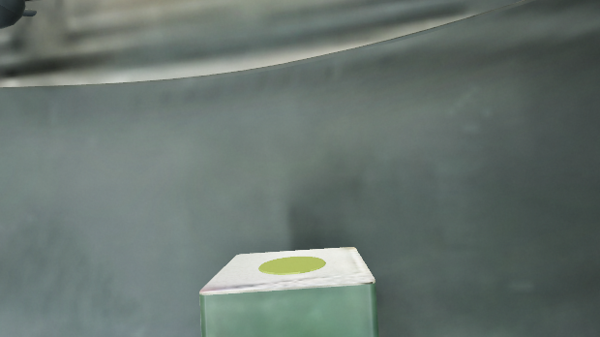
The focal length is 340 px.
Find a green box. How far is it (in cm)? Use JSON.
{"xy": [297, 313], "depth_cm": 6.9}
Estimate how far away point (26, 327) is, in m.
0.129
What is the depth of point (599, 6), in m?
0.134
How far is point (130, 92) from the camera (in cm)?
12.8
